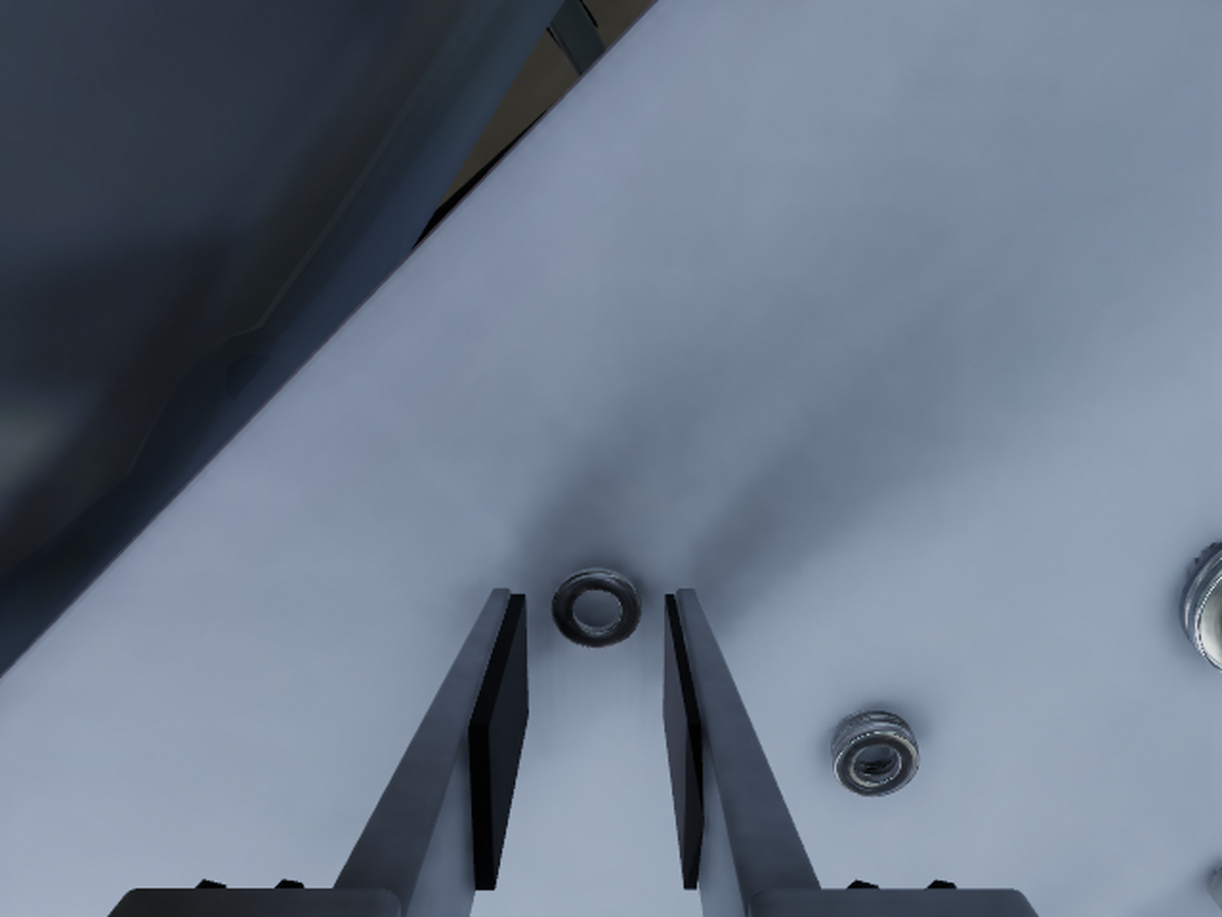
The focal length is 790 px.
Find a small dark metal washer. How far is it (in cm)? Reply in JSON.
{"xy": [577, 637], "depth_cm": 17.5}
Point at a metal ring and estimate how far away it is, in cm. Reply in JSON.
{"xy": [844, 778], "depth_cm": 18.4}
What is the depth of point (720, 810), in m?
0.098
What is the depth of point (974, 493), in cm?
16.5
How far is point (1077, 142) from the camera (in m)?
0.140
